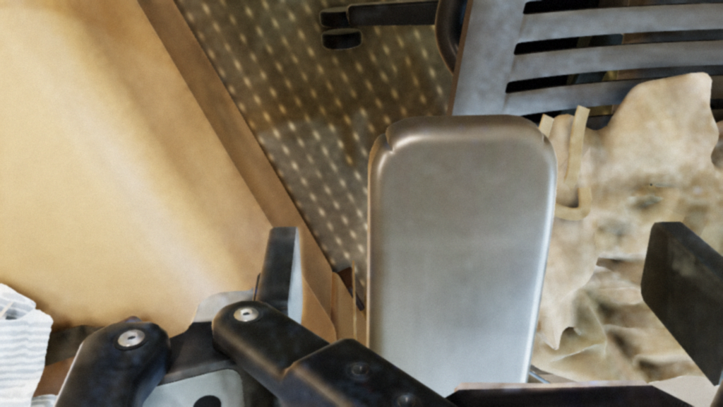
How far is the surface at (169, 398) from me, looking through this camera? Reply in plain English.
The picture puts the surface at (169, 398) at a depth of 10.7 cm.
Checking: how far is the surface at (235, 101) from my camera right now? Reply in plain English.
In camera coordinates, the surface at (235, 101) has a depth of 84.9 cm.
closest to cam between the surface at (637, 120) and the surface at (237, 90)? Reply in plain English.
In the comparison between the surface at (637, 120) and the surface at (237, 90), the closer to the camera is the surface at (637, 120).
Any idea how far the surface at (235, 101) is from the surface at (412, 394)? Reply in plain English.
A string stretched from the surface at (235, 101) to the surface at (412, 394) would measure 79.8 cm.
